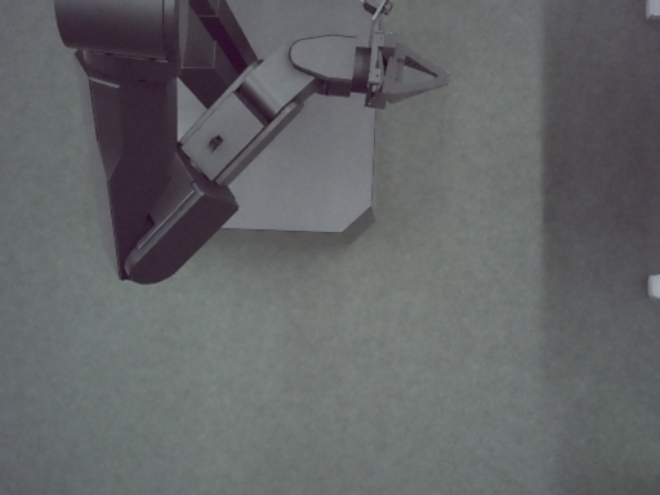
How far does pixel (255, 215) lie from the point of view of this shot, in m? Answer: 1.46
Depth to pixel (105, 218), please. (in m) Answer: 0.82
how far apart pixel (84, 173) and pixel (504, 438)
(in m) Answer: 1.29
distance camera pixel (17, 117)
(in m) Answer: 1.83
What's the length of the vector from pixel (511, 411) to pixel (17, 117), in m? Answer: 1.53
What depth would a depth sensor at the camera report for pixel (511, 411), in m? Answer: 1.59
